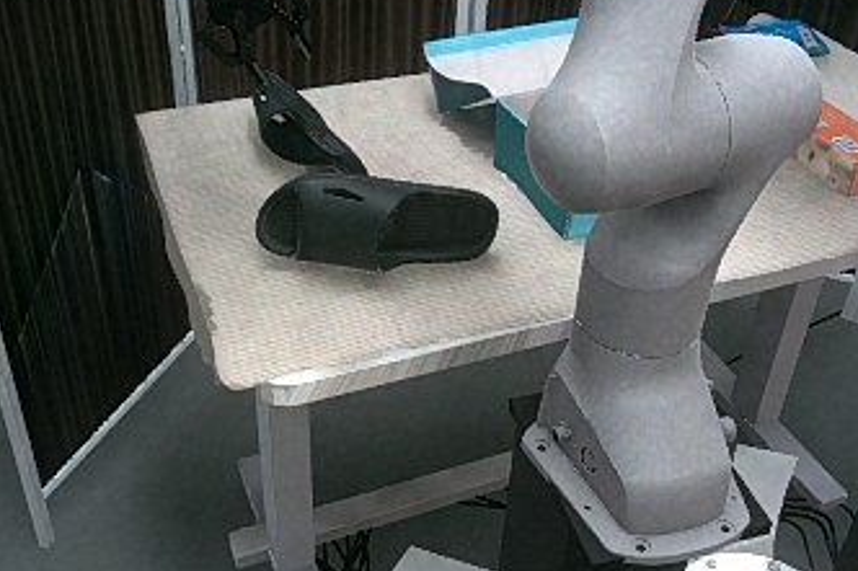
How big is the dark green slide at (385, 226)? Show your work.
Actual span ≈ 27.1 cm
Edges: (258, 209), (493, 241)
Apparent span = sqrt((493 - 258)^2 + (241 - 209)^2) = 237 px
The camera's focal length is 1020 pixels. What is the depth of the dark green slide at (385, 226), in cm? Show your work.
Depth = focal length * actual span / apparent span = 1020 * 27.1 / 237 = 116.6 cm
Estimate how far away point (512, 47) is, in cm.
154.6
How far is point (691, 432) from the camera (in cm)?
86.0
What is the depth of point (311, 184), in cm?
111.4
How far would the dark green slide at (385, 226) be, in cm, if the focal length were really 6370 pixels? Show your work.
Depth = focal length * actual span / apparent span = 6370 * 27.1 / 237 = 728.4 cm
